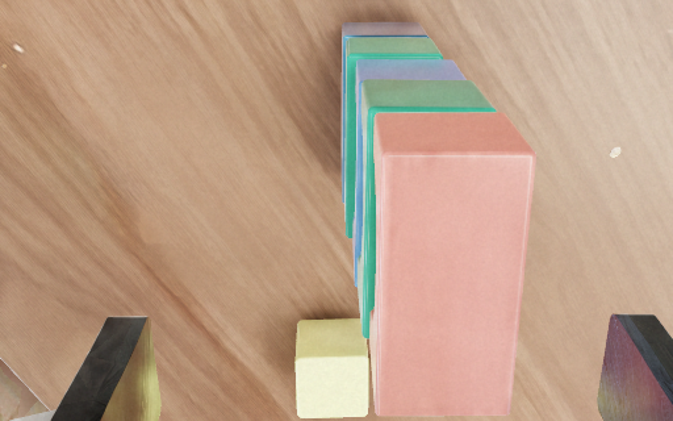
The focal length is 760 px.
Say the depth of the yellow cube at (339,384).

The yellow cube at (339,384) sits about 300 mm away.

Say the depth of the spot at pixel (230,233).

The spot at pixel (230,233) sits about 309 mm away.

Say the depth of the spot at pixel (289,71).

The spot at pixel (289,71) sits about 284 mm away.

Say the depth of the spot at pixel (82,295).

The spot at pixel (82,295) sits about 319 mm away.

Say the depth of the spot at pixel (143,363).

The spot at pixel (143,363) sits about 131 mm away.

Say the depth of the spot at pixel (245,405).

The spot at pixel (245,405) sits about 341 mm away.

